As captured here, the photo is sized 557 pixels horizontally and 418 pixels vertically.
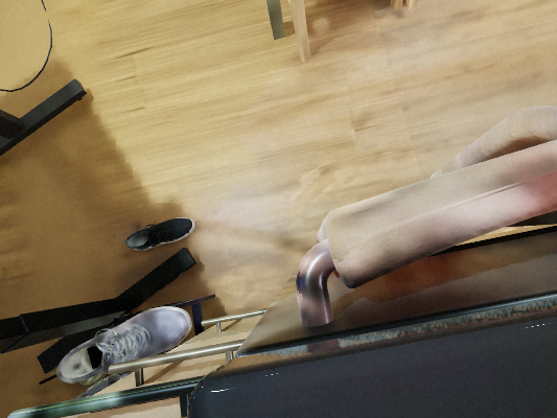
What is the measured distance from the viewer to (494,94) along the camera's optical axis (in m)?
1.035

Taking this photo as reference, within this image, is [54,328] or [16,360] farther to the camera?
[16,360]

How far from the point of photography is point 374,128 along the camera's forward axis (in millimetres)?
1076

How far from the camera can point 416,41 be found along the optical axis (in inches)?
43.99

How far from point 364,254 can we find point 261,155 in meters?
1.001

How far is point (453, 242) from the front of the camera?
0.162 m

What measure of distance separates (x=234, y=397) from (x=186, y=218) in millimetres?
1021

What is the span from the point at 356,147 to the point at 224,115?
1.763 feet

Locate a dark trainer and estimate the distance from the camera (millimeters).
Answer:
[180,232], 1059 millimeters

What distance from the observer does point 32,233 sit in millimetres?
1190

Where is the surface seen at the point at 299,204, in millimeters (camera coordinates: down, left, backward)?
(-17, -79, -1062)

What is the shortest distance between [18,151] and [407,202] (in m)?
1.625

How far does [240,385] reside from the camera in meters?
0.102

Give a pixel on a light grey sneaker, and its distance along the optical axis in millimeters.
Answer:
(77, 365), 705 millimeters

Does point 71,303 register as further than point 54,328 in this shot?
Yes

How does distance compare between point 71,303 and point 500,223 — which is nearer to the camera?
point 500,223

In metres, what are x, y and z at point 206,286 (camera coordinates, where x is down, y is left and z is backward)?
(0.278, 0.254, -1.053)

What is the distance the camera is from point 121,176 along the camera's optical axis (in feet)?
3.884

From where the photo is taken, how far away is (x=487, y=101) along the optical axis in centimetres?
103.4
